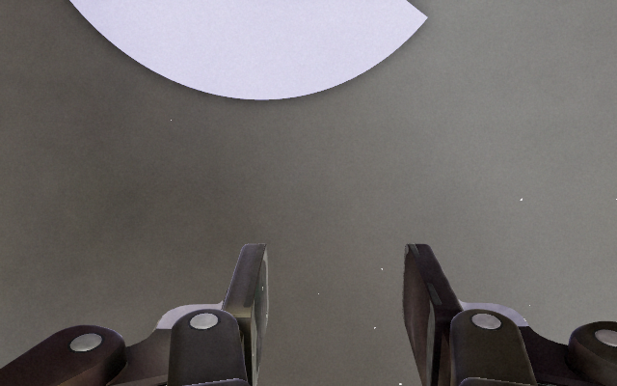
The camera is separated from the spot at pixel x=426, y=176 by 36.8 centimeters.
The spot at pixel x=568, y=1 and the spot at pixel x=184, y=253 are 30.8 centimeters apart.
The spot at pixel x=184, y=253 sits 37.8 centimeters from the camera.
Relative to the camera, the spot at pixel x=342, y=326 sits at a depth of 41.9 centimeters.
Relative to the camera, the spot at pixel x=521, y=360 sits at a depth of 8.0 centimeters.
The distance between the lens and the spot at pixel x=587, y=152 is 37.0 centimeters.
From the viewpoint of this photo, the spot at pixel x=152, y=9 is 30.3 centimeters away.
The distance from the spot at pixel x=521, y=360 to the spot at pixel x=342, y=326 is 34.8 centimeters.
